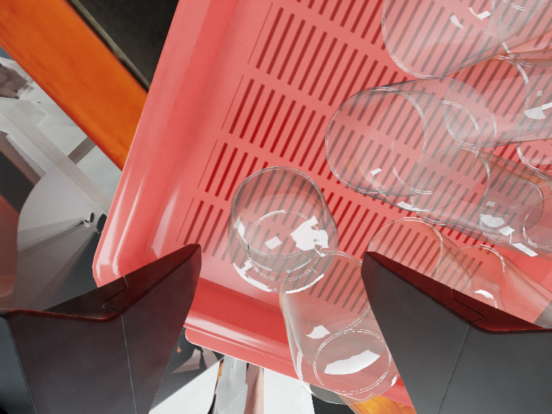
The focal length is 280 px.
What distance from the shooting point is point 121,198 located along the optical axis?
13.4 cm

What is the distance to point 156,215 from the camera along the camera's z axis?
0.503 feet

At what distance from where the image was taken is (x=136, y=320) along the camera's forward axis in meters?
0.063

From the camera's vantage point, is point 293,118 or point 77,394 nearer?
point 77,394

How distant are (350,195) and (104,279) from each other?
0.453 feet

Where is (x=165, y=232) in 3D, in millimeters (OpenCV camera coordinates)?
(-62, 14, 159)

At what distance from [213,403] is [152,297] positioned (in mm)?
476

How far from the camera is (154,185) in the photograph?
5.49 inches

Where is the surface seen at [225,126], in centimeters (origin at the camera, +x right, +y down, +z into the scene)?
(-2.6, -4.1, 14.5)

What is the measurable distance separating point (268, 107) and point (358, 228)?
0.084 metres

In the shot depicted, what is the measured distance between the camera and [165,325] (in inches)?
3.06

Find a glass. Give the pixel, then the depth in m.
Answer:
(267,241), 0.114 m

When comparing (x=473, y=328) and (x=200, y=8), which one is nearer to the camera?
(x=473, y=328)

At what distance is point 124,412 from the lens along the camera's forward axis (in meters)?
0.061

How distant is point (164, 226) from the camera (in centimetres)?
15.8

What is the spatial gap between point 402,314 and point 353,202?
0.274 feet

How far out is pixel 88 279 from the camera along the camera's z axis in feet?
1.726
